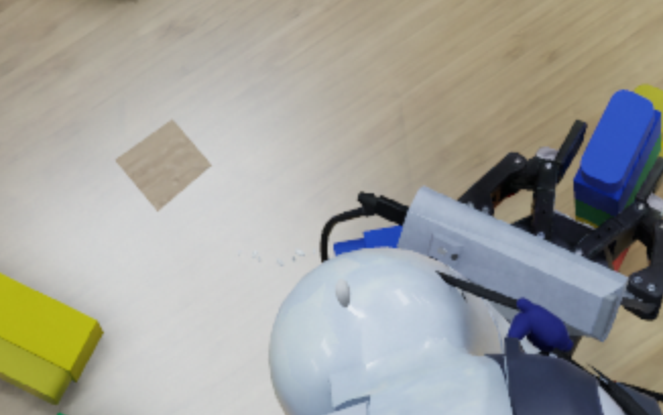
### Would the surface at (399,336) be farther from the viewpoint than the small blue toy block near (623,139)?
Nope

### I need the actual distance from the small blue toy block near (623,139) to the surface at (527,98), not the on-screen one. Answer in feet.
About 0.7 ft

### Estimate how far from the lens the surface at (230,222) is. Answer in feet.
About 7.8 ft

